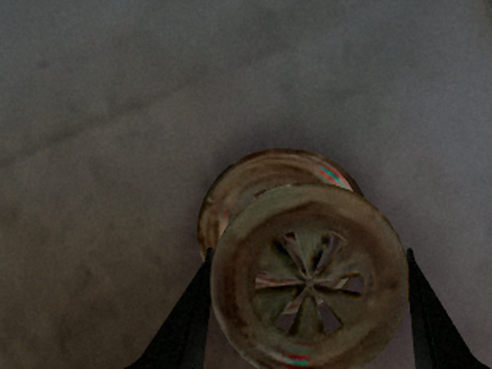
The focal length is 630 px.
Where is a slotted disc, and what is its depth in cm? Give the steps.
Pixel: (338, 213)
Opposite edges: (210, 282), (408, 282)
Size in pixels = 408 - 210 = 198 px
Physical size ≈ 3.7 cm
Distance from the camera = focal length * physical size / size in pixels = 630 * 3.7 / 198 = 11.8 cm
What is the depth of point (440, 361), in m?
0.09
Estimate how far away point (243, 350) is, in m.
0.12
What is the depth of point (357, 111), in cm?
14.9
